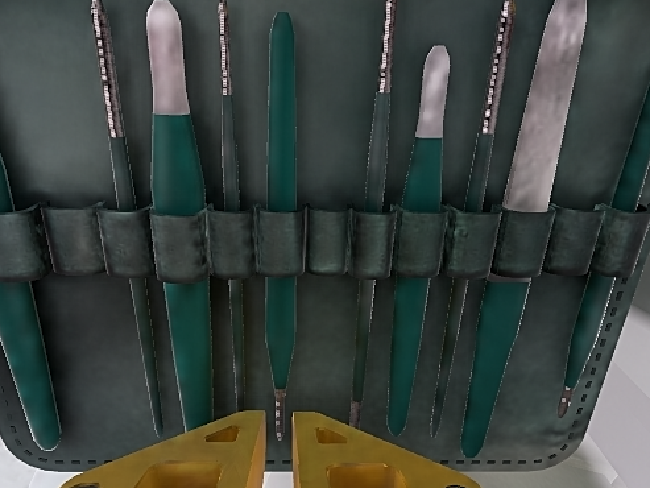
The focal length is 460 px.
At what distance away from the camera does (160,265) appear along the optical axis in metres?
0.08

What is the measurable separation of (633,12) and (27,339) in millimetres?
118

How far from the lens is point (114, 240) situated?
7.7 centimetres

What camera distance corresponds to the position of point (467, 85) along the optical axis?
0.07 m

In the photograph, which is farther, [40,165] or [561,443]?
[561,443]

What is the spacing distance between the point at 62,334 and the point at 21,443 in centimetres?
3.3

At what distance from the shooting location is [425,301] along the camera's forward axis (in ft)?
0.29

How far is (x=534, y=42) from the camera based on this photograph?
7.3 cm

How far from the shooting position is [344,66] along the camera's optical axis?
73 millimetres

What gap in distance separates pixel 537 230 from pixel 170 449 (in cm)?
7.1

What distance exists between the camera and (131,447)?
0.341 ft

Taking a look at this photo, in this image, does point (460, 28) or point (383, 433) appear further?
point (383, 433)

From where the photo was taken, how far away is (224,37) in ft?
0.22

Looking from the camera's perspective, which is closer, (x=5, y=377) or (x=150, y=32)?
(x=150, y=32)

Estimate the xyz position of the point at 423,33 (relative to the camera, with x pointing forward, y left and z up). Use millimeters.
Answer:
(72, -15, 33)

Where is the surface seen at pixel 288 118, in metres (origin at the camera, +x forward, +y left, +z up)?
(0.074, 0.006, 0.020)

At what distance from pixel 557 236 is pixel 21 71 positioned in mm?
94
